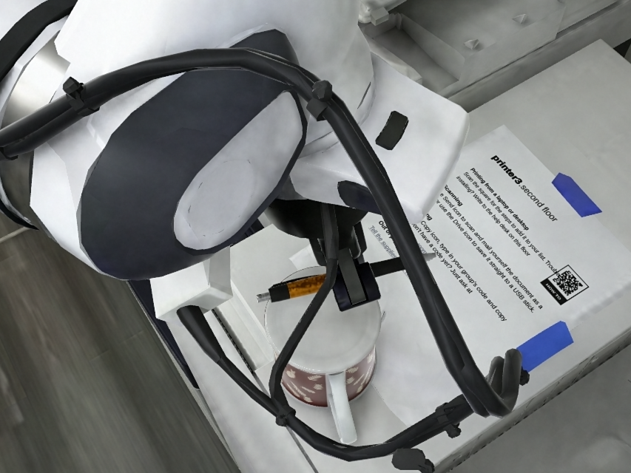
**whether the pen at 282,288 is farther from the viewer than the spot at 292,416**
yes

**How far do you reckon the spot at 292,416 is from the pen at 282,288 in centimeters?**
about 21.1 cm

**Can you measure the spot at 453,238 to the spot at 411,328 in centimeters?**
about 10.5 cm

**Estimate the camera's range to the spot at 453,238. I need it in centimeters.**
about 71.8 cm

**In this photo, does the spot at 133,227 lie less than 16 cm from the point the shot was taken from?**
no

